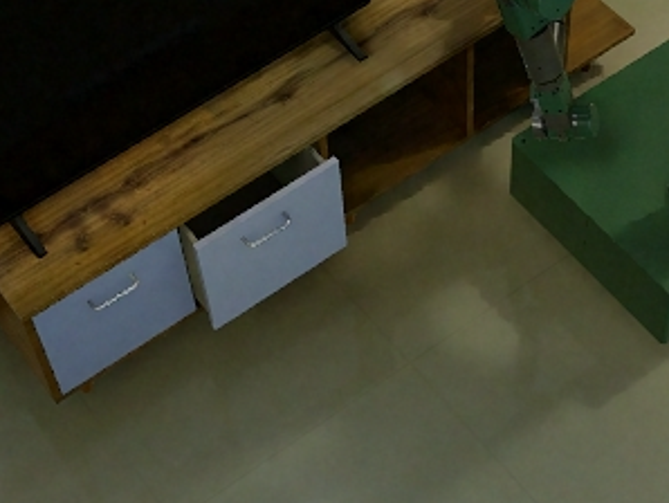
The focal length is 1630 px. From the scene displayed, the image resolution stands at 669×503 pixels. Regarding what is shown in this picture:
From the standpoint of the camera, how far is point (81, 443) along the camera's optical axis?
344.7 centimetres

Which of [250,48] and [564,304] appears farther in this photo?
[564,304]

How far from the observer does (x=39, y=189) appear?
125.08 inches

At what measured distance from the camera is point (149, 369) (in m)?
3.540

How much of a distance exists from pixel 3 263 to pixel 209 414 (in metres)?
0.582

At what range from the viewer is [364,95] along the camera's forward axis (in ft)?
11.003

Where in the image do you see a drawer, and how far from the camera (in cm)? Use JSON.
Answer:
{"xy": [93, 319], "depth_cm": 325.5}

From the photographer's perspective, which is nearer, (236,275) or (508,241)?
(236,275)

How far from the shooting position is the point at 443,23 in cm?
345.0

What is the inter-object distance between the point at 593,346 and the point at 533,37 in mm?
844

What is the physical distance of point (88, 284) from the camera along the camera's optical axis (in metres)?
3.161

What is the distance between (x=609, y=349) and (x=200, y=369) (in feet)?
2.880

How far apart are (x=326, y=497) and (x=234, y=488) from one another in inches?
7.56

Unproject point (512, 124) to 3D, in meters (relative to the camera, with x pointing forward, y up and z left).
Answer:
(3.856, 0.299, -0.421)

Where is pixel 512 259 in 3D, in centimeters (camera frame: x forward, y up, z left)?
(364.3, -1.7, -39.7)

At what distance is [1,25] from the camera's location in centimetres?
280.7

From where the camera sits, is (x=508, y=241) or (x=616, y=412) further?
(x=508, y=241)

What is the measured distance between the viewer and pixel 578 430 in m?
3.397
